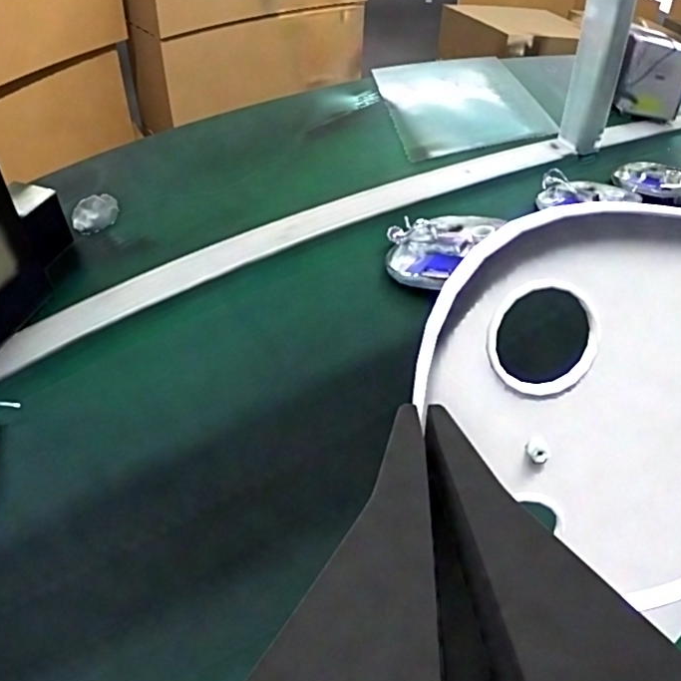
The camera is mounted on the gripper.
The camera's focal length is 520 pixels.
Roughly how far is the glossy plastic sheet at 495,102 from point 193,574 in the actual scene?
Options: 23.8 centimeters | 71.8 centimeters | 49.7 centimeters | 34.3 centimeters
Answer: 71.8 centimeters
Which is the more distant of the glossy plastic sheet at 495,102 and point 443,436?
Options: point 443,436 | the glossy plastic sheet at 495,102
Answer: the glossy plastic sheet at 495,102
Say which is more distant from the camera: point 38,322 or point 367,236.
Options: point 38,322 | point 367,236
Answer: point 367,236
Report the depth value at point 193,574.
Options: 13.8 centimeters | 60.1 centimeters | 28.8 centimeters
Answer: 28.8 centimeters
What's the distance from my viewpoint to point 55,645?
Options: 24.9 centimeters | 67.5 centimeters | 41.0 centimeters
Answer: 24.9 centimeters
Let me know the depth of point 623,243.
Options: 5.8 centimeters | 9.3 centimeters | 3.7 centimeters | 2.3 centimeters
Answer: 9.3 centimeters
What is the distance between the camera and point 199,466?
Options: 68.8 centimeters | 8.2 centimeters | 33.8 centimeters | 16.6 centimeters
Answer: 33.8 centimeters
